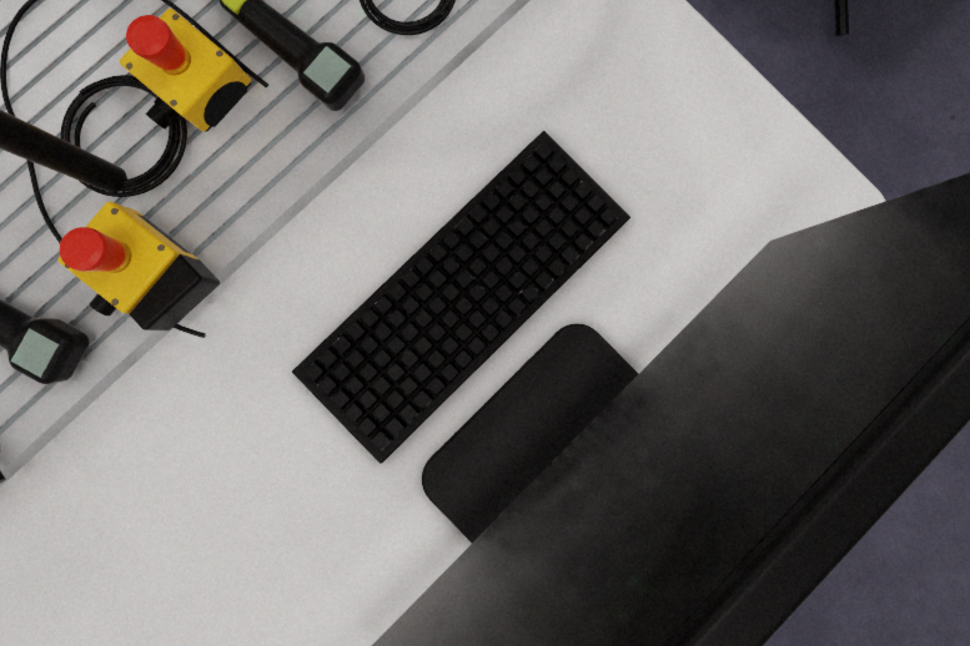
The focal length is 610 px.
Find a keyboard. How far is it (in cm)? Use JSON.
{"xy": [360, 362], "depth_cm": 60.9}
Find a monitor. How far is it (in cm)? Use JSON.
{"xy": [627, 499], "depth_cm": 31.8}
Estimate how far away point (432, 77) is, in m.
0.627
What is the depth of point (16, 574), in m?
0.602
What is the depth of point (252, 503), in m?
0.615
